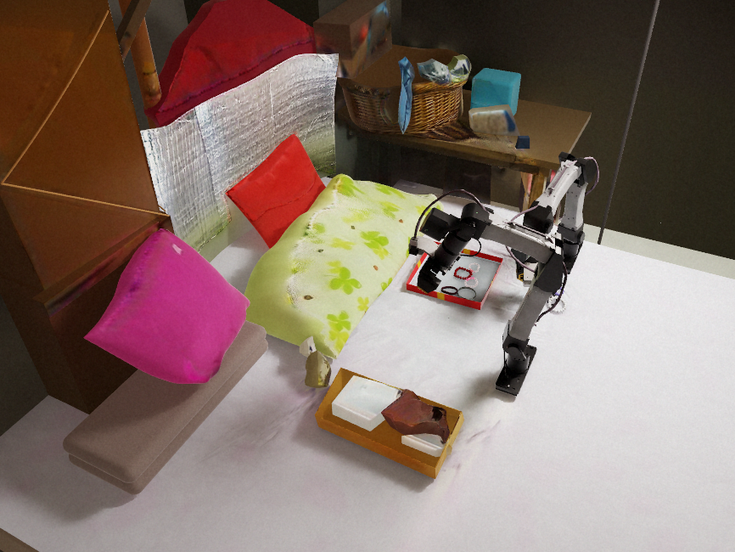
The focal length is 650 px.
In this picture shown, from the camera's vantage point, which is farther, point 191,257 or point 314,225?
point 314,225

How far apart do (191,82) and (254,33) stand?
37.8cm

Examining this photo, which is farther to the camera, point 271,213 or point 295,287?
point 271,213

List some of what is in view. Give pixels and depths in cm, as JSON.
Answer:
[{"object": "carton", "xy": [371, 30], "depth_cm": 255.5}, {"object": "white rectangular block", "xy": [360, 398], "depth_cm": 180.3}, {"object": "magenta pillow", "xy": [181, 319], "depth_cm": 167.6}, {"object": "orange open box", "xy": [391, 439], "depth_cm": 175.3}, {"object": "wicker basket", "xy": [373, 98], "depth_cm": 249.4}]

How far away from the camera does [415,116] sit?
253.3 centimetres

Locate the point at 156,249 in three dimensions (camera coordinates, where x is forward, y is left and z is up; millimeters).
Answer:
(1717, 555, 71)

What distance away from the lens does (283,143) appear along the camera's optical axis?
253.5 centimetres

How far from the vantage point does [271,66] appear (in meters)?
2.40

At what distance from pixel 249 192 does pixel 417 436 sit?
1.14 meters

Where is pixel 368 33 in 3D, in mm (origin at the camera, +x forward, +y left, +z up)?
(2541, -5, 954)

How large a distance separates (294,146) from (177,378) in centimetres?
120.1

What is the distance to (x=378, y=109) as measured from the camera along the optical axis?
2524mm

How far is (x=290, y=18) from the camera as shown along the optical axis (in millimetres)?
2451

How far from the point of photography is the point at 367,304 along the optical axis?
83.20 inches

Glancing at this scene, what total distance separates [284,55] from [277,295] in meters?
0.98

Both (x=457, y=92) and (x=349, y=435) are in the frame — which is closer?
(x=349, y=435)

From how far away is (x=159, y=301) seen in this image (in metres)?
1.65

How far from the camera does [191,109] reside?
6.917 ft
